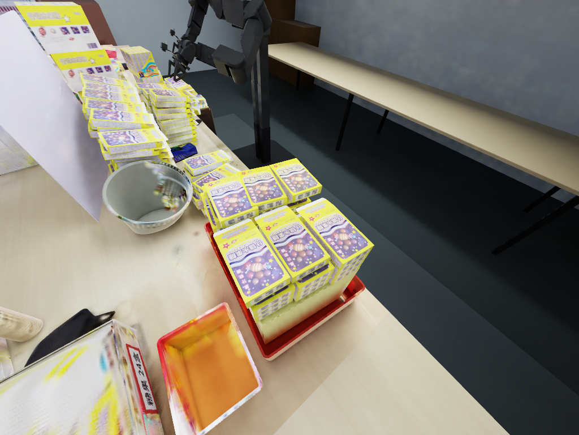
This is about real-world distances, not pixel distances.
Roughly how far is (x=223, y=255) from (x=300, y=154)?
7.698 feet

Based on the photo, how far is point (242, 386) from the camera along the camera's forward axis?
568 mm

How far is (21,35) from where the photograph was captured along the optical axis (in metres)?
0.778

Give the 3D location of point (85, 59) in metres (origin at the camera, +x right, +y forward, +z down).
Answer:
(-0.980, 0.995, -0.757)

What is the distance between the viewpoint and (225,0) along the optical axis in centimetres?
122.7

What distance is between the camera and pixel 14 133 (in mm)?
613

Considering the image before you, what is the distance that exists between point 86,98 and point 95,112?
0.447 ft

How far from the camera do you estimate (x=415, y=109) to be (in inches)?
75.83

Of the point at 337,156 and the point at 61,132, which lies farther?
the point at 337,156

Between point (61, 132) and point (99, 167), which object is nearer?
point (61, 132)

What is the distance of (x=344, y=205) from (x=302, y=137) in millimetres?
1351

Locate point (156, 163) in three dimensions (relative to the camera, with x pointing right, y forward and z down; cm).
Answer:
(-51.3, 80.2, -20.9)

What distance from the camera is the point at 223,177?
0.886m

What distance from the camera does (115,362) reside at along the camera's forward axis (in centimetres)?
49.1

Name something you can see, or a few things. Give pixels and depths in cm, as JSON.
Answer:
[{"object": "white printed box", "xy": [151, 425], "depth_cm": 47.4}, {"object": "candy box", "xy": [169, 98], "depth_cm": 105.6}, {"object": "grey plastic waste basket", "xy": [154, 190], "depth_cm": 87.8}, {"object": "candy carton", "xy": [255, 272], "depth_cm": 41.7}, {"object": "display box", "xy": [44, 18], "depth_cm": 85.7}]

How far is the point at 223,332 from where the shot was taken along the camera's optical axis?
650 millimetres

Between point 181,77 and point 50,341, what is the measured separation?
1186 mm

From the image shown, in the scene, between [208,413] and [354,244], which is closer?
[354,244]
